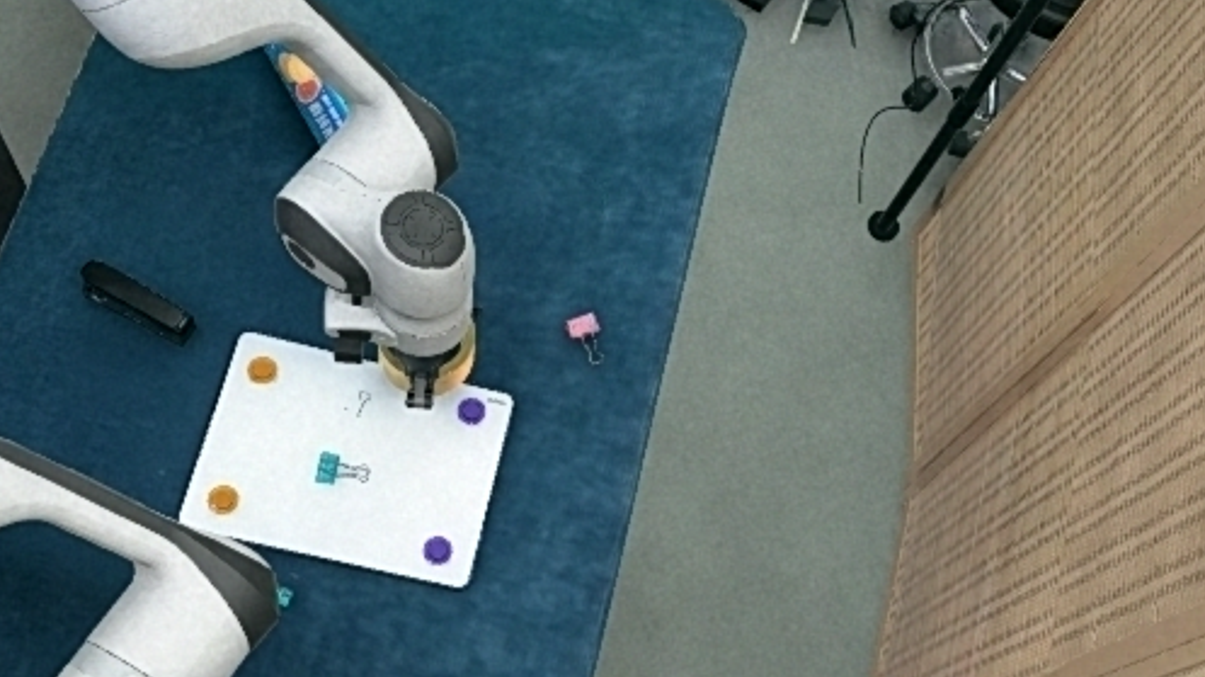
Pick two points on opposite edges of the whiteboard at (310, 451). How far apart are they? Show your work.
True size ≈ 30.1 cm
Edge pixels: (206, 426), (491, 496)
Size in pixels = √((491 - 206)² + (496 - 426)²) = 293 px
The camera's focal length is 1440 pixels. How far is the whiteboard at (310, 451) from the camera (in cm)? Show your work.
Distance from the camera = focal length × true size / size in pixels = 1440 × 30.1 / 293 = 147.9 cm
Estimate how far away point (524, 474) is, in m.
1.566
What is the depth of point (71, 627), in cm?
140.7
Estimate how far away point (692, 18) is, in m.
1.820
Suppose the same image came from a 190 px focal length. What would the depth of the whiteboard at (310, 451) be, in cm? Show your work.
Distance from the camera = focal length × true size / size in pixels = 190 × 30.1 / 293 = 19.5 cm
